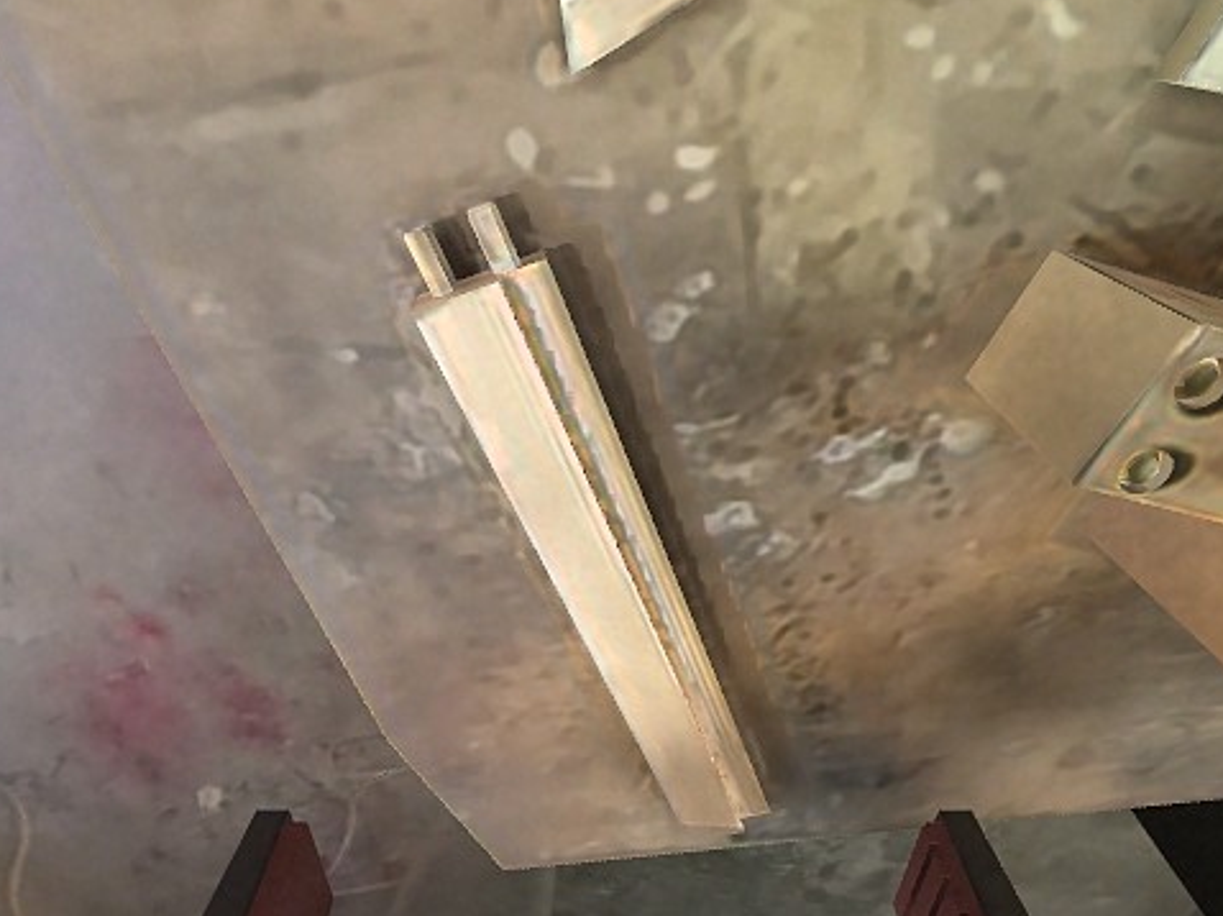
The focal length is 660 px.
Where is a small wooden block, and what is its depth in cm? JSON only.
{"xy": [1086, 344], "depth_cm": 17.4}
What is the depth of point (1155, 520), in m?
0.22
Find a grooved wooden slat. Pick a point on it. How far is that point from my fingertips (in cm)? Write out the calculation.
Where the fingertips would meet: at (612, 765), depth ≈ 11.0 cm
Grooved wooden slat: at (525, 359), depth ≈ 18.9 cm
Ahead = object depth - fingertip depth = 18.9 - 11.0 = 7.9 cm
Right of the fingertips ≈ -2.4 cm
Down from the fingertips ≈ -7.0 cm
Distance = √(ahead² + right² + down²) = √(7.9² + (-2.4)² + (-7.0)²) = 10.8 cm
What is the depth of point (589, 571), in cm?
22.7
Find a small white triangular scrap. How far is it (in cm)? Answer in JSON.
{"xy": [610, 8], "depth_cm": 16.0}
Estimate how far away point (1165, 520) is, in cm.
21.6
